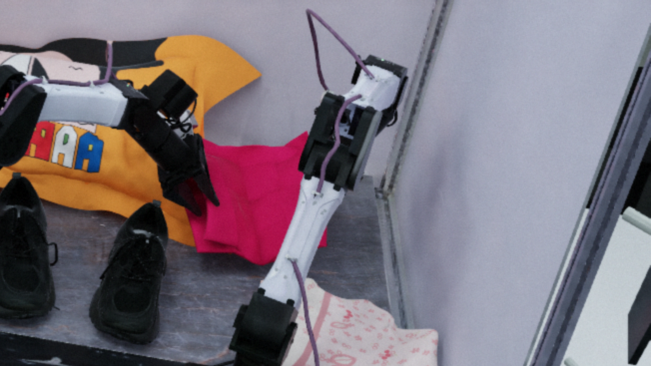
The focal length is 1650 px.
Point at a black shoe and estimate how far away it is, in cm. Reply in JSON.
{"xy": [138, 290], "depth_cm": 253.4}
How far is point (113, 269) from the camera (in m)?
2.584
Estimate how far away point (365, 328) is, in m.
2.669
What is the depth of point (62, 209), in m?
2.812
